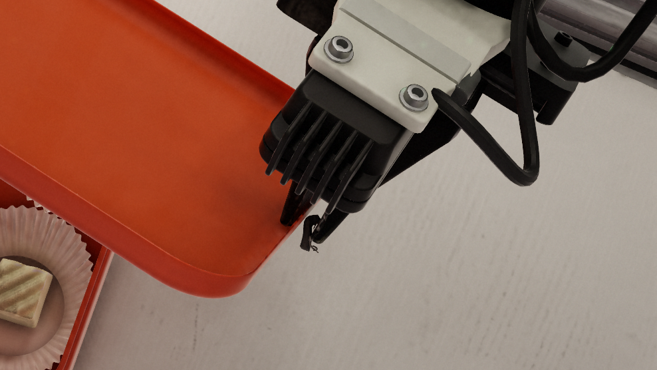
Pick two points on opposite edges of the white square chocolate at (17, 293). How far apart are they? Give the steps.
Actual size ≈ 2.7 cm
Opposite edges: (9, 320), (27, 265)
Size in the image = √((27 - 9)² + (320 - 265)²) = 58 px
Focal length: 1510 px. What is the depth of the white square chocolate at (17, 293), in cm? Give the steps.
Distance = focal length · actual size / size in the image = 1510 · 2.7 / 58 = 70.3 cm
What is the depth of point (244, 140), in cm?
58.8
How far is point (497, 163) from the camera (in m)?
0.424
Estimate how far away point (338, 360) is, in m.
0.712
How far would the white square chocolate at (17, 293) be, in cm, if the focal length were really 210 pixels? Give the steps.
Distance = focal length · actual size / size in the image = 210 · 2.7 / 58 = 9.8 cm
